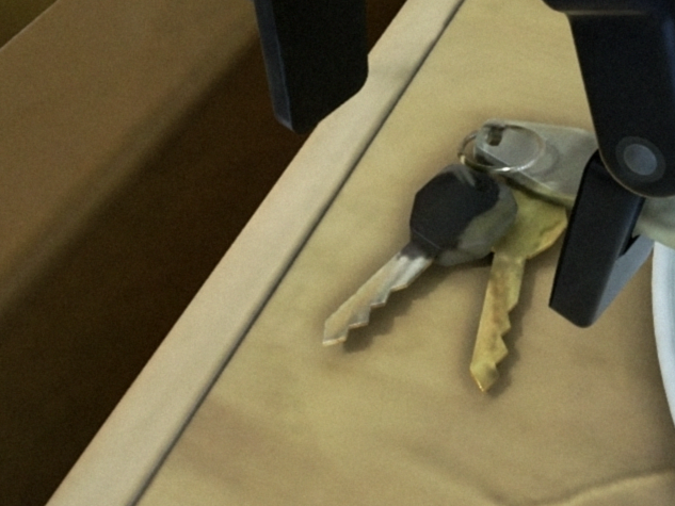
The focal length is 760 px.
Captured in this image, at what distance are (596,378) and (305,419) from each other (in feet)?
0.23

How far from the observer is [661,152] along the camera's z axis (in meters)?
0.08

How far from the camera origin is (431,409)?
18.6 centimetres

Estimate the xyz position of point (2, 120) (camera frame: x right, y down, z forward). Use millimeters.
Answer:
(-137, -54, 308)

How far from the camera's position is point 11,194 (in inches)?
11.21

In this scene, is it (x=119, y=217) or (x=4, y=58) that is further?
(x=4, y=58)

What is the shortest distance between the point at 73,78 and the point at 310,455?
21.4 centimetres

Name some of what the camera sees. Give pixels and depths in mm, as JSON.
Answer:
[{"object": "keys", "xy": [520, 223], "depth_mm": 209}]

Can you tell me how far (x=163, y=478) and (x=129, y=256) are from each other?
0.489 feet

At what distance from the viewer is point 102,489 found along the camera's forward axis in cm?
18.0

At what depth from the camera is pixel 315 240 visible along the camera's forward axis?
217mm

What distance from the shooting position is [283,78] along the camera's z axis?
0.14 m

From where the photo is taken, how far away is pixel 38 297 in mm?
272

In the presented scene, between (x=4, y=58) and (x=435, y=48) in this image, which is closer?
(x=435, y=48)

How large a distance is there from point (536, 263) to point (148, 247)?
178mm

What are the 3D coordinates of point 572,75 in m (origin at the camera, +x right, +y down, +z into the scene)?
(0.077, -0.058, 0.247)

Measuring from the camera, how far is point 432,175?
0.23 meters

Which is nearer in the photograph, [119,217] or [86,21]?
[119,217]
